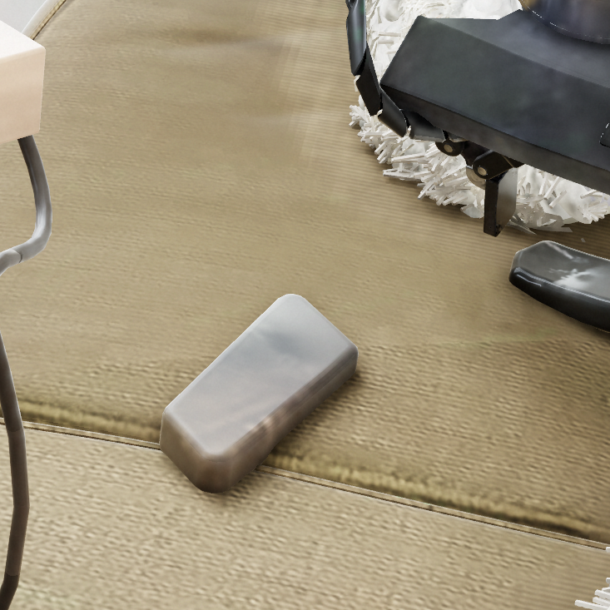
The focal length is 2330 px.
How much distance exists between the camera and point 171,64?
4.149 ft

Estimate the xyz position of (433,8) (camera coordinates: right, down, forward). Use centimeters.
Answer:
(6.6, -15.1, 118.6)

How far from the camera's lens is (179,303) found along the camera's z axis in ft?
3.50

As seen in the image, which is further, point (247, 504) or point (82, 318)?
point (82, 318)

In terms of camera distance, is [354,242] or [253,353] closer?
[253,353]

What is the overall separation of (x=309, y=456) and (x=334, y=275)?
143 mm

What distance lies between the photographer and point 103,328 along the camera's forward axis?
41.15 inches

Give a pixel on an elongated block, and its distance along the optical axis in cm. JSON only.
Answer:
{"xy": [232, 436], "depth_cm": 96.0}

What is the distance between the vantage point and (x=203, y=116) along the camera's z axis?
1.22 m

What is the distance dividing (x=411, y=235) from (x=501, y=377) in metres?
0.12

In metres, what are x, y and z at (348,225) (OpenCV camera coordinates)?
(0.021, -0.039, 1.143)

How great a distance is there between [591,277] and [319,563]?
0.859ft

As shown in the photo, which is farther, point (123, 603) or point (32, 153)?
point (123, 603)

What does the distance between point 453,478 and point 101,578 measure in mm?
171

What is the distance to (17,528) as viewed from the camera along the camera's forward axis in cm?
73.6

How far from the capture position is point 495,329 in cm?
108.3

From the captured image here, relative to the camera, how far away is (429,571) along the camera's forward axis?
3.042 ft

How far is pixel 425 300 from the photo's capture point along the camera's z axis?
1094 mm
